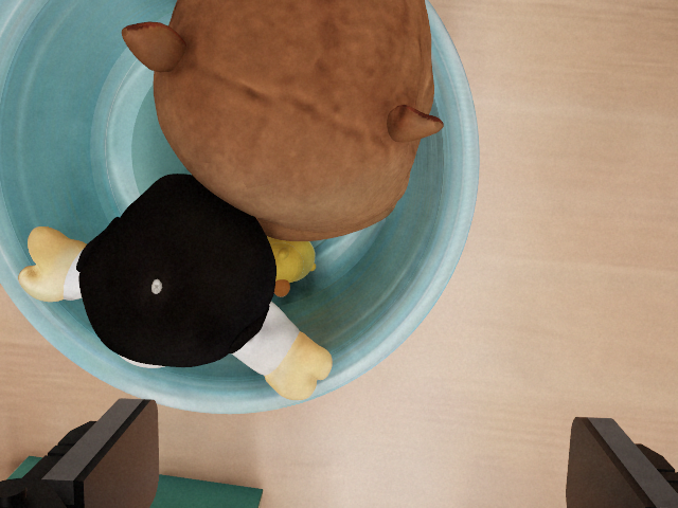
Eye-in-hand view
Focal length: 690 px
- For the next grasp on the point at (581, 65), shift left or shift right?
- right
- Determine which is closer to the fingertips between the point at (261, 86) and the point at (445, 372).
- the point at (261, 86)
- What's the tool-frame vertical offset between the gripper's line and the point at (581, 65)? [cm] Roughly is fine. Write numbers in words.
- up ten centimetres
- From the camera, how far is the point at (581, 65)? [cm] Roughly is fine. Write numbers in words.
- thirty-nine centimetres
